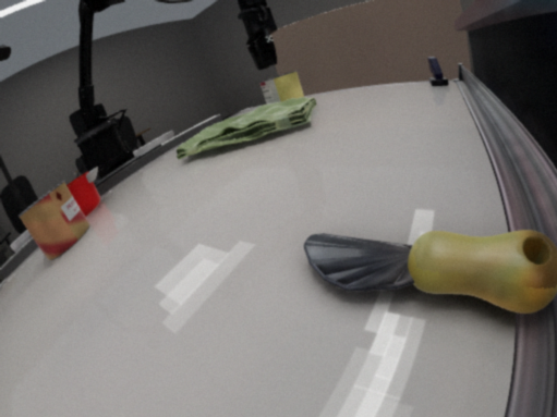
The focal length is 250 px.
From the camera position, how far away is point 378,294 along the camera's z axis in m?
0.07

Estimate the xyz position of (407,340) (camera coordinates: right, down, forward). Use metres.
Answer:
(0.033, 0.034, 0.053)

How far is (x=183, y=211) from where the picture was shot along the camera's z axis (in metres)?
0.16

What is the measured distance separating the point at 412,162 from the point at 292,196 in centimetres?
7.0

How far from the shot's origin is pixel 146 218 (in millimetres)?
178

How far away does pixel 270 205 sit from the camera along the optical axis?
13.4 cm

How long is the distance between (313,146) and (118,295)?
0.548 ft

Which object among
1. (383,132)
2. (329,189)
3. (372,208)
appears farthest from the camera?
(383,132)

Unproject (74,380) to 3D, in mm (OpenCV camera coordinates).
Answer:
(-84, 71, 62)

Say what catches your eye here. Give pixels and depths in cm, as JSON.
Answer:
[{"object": "green rag", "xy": [302, 107], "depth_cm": 27.7}]

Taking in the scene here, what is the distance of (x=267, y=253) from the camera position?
101mm

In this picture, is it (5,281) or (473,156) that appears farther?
(5,281)

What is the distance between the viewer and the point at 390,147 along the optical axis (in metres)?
0.15

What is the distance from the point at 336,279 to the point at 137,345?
0.08 meters

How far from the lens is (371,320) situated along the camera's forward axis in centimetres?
6.2

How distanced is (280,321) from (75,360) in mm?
96

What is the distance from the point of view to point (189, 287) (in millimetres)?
97

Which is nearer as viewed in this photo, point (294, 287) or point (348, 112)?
point (294, 287)
